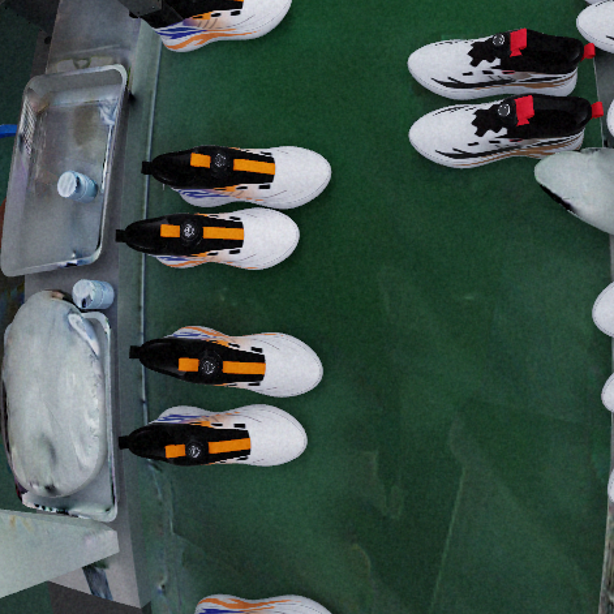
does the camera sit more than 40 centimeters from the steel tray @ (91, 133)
yes
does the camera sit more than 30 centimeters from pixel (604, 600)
yes
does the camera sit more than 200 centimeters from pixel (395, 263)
no
